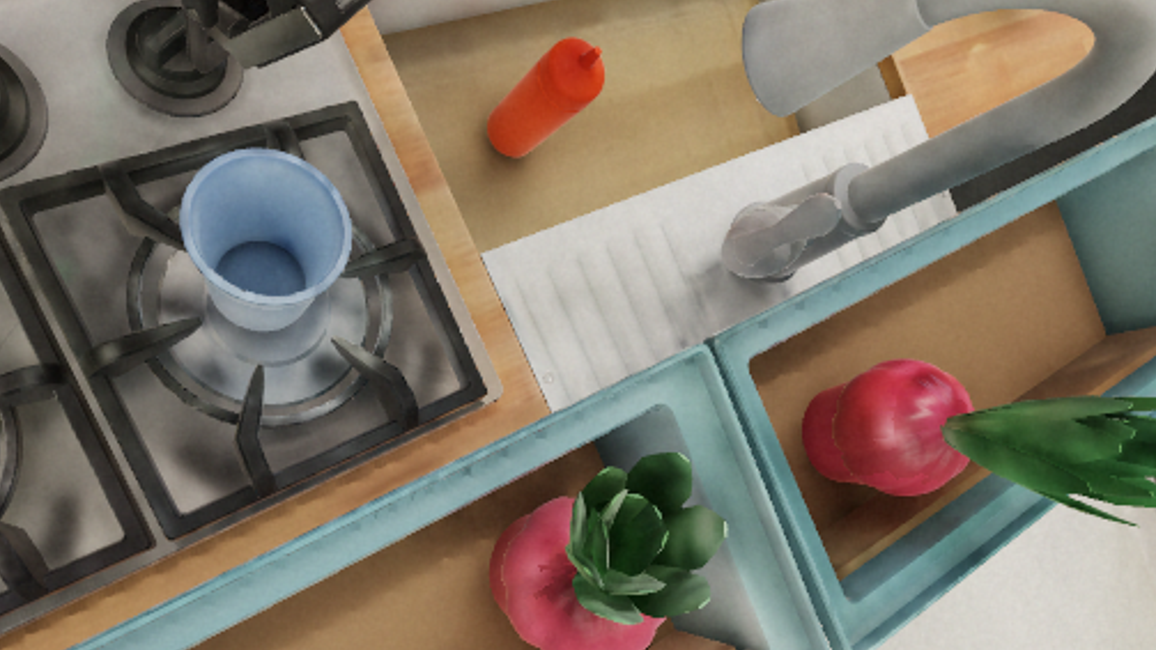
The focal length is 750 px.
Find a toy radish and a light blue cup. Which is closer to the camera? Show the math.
Toy radish: pixel (555, 577), depth: about 18.2 cm
Light blue cup: pixel (286, 235), depth: about 28.8 cm
Compare the depths: 18.2 < 28.8
Closer: toy radish
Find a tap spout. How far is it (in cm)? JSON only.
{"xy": [789, 42], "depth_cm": 25.3}
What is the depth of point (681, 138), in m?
0.524
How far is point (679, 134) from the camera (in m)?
0.523
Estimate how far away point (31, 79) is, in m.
0.278
